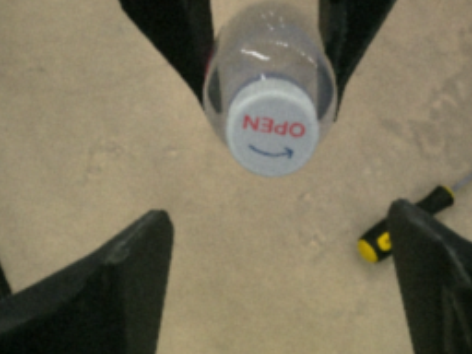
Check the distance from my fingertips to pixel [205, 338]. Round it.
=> It measures 0.29 m.
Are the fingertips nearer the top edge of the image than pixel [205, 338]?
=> Yes.
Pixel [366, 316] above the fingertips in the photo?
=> No.
